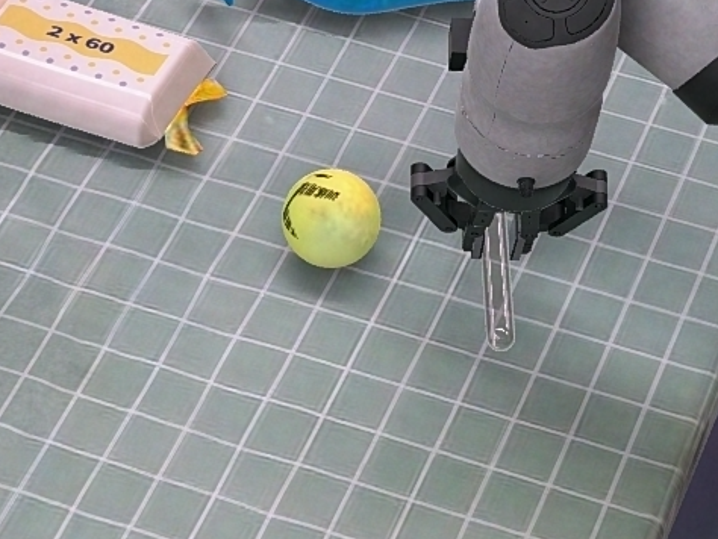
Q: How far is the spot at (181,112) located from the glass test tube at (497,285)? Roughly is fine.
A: approx. 0.3 meters
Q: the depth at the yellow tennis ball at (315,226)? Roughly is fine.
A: approx. 2.1 meters
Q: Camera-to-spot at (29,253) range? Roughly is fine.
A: approx. 2.2 meters
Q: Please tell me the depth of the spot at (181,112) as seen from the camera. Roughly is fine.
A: approx. 2.3 meters
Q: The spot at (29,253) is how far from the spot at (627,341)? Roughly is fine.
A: approx. 0.4 meters
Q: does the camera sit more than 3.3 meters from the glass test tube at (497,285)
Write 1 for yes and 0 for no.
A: 0
